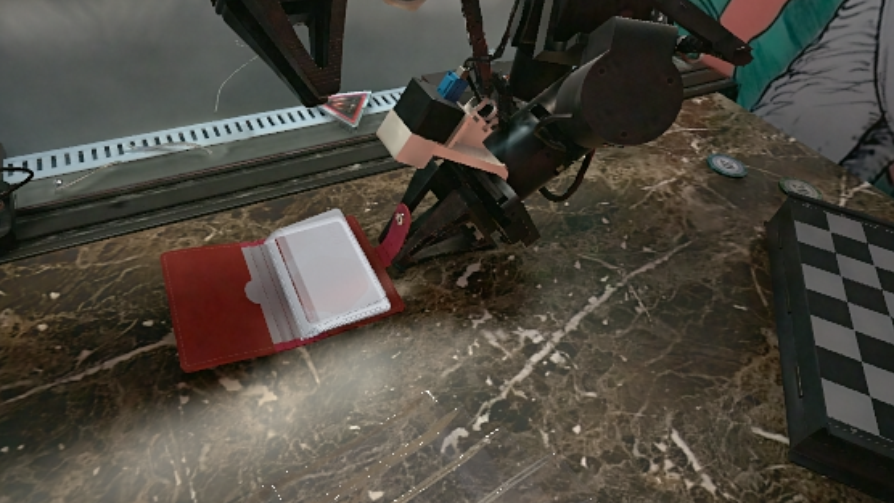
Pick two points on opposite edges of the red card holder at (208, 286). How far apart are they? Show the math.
Actual size ≈ 16.5 cm
Opposite edges: (170, 315), (393, 258)
Size in pixels = √((393 − 170)² + (315 − 258)²) = 230 px
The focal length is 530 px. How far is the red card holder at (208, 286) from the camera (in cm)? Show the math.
Depth = focal length × actual size ÷ size in pixels = 530 × 16.5 ÷ 230 = 38.0 cm
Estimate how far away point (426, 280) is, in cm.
41.1
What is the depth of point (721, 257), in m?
0.457
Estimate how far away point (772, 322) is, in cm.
41.0
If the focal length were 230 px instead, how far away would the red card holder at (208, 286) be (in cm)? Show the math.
Depth = focal length × actual size ÷ size in pixels = 230 × 16.5 ÷ 230 = 16.5 cm
